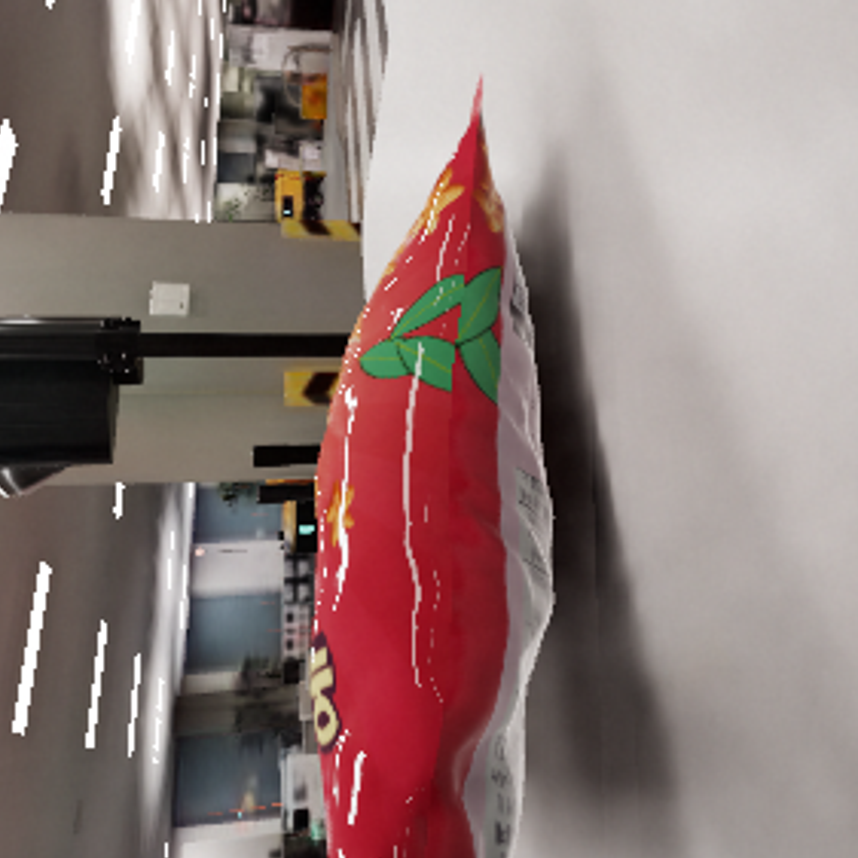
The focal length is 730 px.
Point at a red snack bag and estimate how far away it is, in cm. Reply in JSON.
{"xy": [410, 719], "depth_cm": 13.1}
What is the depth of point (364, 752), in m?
0.14
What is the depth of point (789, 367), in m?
0.12
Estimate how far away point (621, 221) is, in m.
0.17
